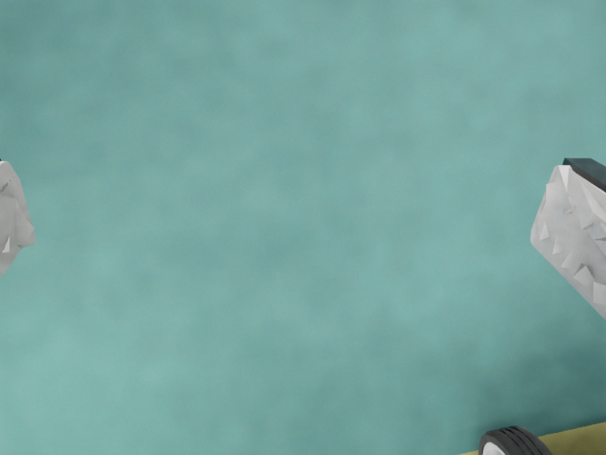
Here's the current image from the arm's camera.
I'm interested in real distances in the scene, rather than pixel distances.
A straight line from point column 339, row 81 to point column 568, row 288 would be 443 mm long.
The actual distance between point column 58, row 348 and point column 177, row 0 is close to 493 mm.
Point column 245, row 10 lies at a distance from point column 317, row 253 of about 343 mm.
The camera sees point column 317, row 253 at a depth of 602 mm.
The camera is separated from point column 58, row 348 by 584 mm.
